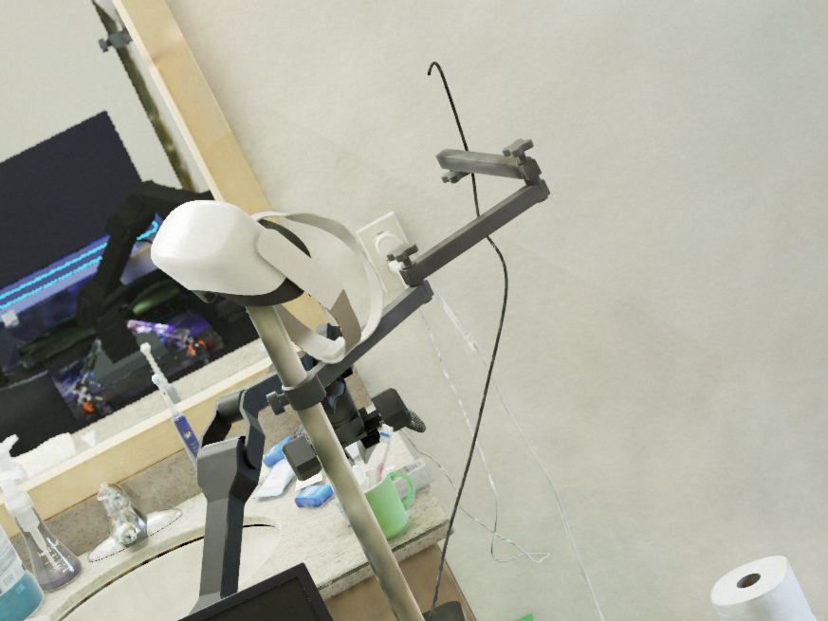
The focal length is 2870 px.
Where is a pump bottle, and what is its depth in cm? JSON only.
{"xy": [52, 570], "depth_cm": 441.7}
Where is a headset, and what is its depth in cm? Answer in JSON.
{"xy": [205, 229], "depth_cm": 317.2}
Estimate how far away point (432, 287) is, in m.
4.474
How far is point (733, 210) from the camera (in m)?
4.580
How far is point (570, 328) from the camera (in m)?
4.585
